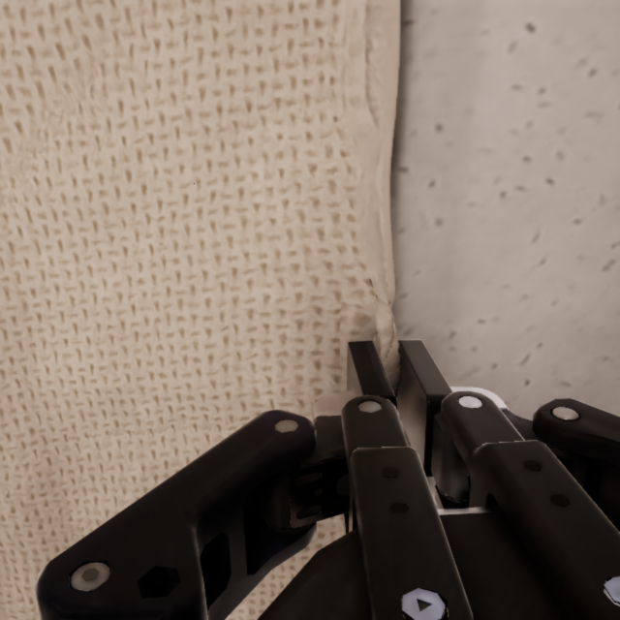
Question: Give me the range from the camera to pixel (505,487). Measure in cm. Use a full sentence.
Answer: In this image, the depth of pixel (505,487) is roughly 9.4 cm.

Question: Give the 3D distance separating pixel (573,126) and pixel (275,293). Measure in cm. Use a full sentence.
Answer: A string stretched from pixel (573,126) to pixel (275,293) would measure 10.2 cm.

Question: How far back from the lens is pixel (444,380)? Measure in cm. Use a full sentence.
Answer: The camera sees pixel (444,380) at a depth of 14.3 cm.

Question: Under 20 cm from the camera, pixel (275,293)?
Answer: yes

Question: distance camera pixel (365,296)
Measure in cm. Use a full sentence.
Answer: Pixel (365,296) is at a depth of 16.7 cm.

